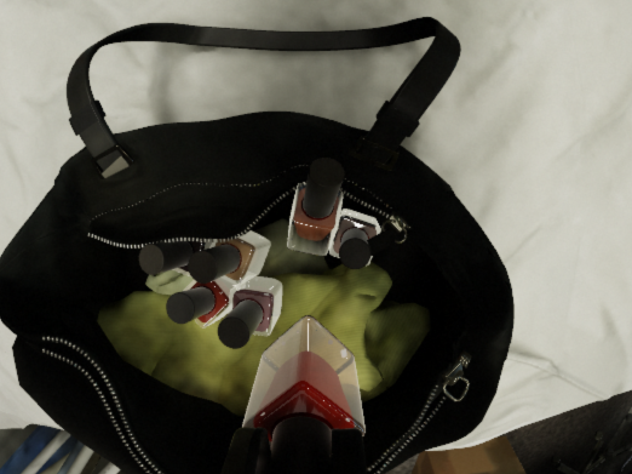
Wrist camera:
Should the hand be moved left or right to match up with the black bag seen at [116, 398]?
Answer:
left
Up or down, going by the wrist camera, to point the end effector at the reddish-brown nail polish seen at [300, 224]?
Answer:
up
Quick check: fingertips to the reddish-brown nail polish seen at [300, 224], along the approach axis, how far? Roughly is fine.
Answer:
5 inches
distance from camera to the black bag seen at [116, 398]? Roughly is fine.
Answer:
6 inches
